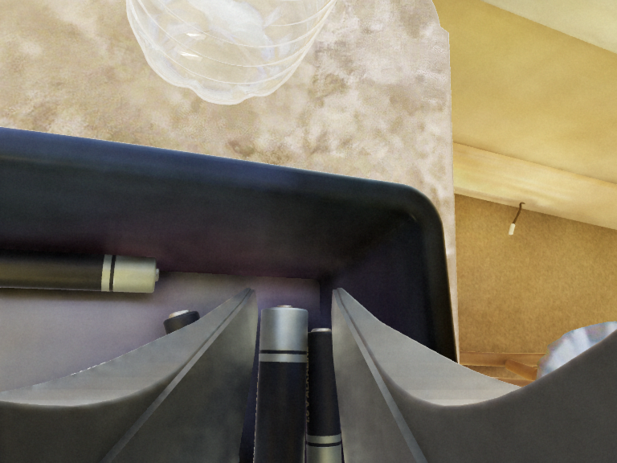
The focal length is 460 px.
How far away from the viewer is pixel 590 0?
0.436m

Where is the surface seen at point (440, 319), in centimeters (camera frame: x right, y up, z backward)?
(3.3, -2.2, -11.3)

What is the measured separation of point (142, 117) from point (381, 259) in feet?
0.300

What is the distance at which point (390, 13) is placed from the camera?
0.673ft

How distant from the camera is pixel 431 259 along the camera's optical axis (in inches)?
4.61

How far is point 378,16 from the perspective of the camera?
20.2cm

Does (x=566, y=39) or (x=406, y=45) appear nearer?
(x=406, y=45)

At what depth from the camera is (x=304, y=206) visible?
0.114 metres

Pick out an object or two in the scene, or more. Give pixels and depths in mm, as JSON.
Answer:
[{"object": "battery", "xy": [283, 377], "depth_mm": 126}]

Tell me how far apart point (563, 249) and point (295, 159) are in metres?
1.024

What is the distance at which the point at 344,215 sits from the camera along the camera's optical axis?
0.119 m

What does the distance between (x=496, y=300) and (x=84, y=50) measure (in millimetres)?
906

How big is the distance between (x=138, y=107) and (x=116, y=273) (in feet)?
0.202

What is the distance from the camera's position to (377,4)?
20.4 centimetres

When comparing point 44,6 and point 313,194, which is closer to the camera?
point 313,194

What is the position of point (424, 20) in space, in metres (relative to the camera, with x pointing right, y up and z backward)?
(0.054, 0.098, -0.212)

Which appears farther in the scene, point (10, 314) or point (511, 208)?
point (511, 208)

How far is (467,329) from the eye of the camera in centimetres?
87.0
